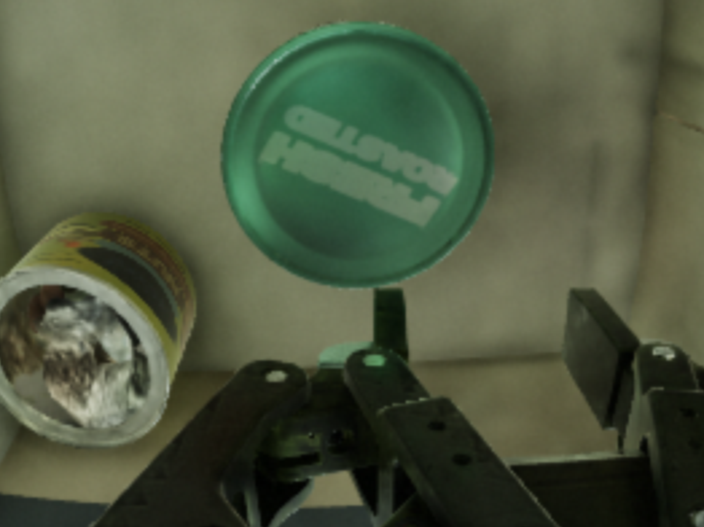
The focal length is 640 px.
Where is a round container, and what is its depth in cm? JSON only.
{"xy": [151, 305], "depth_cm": 23.3}
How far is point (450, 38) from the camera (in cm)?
25.1
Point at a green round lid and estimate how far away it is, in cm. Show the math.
Position in the image: (310, 168)
Opposite edges: (221, 154), (494, 154)
Size in pixels = 494 - 221 = 273 px
True size ~ 8.6 cm
Distance from the camera = focal length * true size / size in pixels = 640 * 8.6 / 273 = 20.2 cm
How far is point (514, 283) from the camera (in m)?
0.299
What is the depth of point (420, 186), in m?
0.204
